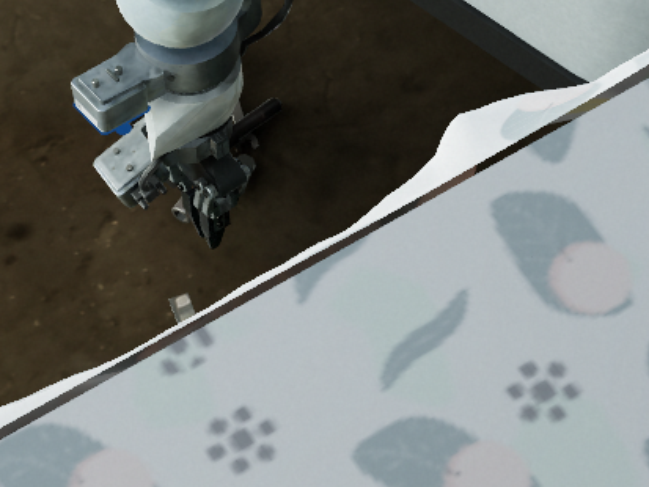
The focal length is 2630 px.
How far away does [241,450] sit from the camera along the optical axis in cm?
124.2

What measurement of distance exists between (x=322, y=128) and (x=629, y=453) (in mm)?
1164

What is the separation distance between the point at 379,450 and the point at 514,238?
0.436 ft

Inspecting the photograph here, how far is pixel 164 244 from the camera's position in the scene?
2.31 meters

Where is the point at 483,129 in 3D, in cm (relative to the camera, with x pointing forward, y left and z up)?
(135.7, -8.2, 5.9)

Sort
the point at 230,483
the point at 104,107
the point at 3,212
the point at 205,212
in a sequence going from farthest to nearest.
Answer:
1. the point at 3,212
2. the point at 205,212
3. the point at 104,107
4. the point at 230,483

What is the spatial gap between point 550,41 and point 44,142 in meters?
0.46

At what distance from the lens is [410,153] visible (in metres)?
2.36

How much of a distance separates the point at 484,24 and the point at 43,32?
41.1cm

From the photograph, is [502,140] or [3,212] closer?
[502,140]

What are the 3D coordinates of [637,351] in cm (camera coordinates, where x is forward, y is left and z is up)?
(126.3, -15.0, -5.2)

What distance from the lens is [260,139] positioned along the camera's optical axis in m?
2.37

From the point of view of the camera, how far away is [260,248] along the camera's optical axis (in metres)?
2.31

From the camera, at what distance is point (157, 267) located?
229.4 cm

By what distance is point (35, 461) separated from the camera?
1242 mm

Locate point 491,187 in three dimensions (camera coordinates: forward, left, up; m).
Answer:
(1.310, -0.083, 0.028)

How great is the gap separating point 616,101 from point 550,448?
0.649ft

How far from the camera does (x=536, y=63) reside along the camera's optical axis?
7.572 feet

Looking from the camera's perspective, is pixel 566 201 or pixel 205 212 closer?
pixel 566 201

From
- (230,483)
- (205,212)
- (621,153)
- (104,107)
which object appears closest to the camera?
(230,483)

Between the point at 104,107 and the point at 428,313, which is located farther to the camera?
the point at 104,107

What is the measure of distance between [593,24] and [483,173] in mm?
925

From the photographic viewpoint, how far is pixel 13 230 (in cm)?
231.0
